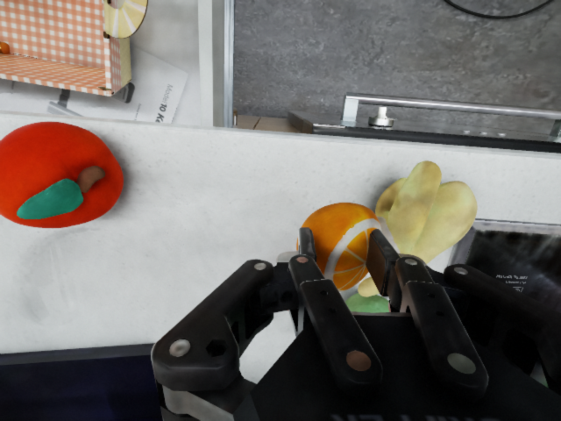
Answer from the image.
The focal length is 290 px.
Seen from the camera, the surface at x=498, y=337 lies at a depth of 10.3cm.
In this image, the depth of the oven knob at pixel x=381, y=118 is roughly 42.4cm.
The camera sees the red plush toy at pixel x=47, y=183 at a depth of 18.7cm.
